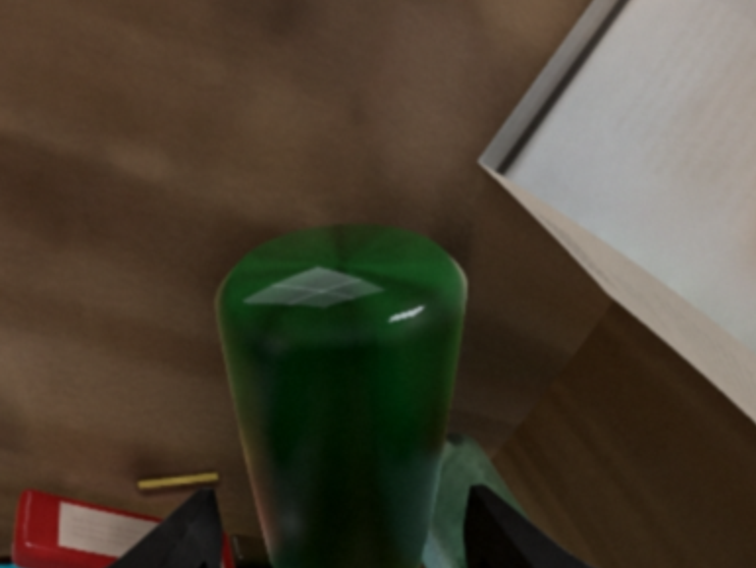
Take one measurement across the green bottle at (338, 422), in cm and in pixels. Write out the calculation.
Physical size ≈ 4.3 cm
Endpoints: (233, 407), (445, 438)
Apparent size = √((445 - 233)² + (438 - 407)²) = 214 px
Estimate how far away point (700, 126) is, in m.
0.073
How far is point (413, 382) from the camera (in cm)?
9.3
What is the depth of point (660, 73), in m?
0.081
